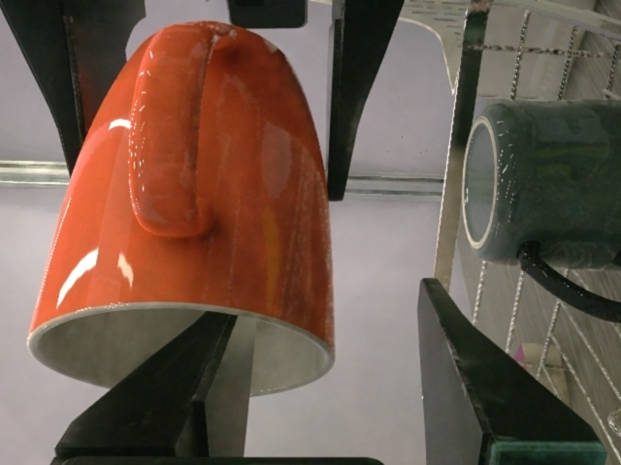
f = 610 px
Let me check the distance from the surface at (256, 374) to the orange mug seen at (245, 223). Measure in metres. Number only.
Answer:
0.074
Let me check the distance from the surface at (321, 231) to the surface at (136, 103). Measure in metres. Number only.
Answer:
0.070
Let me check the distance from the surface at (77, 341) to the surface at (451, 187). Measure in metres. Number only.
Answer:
0.292
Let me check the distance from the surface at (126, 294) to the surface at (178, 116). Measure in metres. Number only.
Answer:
0.043
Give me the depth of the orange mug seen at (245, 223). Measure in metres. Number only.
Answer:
0.151
